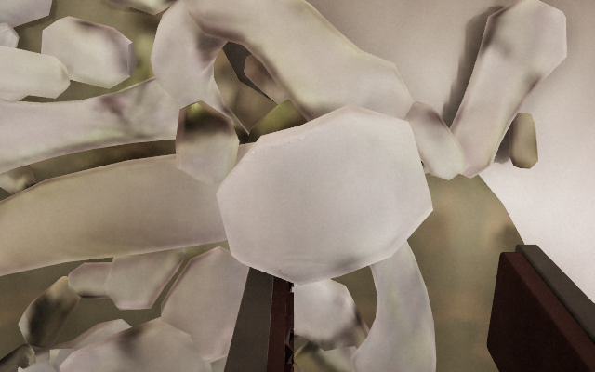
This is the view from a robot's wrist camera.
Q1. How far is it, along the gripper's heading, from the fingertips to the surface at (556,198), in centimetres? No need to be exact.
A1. 3 centimetres

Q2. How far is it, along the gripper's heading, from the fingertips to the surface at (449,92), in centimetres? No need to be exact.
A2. 4 centimetres

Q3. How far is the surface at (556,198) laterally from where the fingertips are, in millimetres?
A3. 40 millimetres to the right

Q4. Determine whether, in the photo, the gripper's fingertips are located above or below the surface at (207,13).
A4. below

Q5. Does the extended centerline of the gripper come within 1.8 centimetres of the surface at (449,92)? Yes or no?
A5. no

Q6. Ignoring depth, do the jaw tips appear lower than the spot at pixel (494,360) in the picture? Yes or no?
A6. no

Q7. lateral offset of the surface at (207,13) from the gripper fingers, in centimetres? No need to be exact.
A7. 3 centimetres to the left

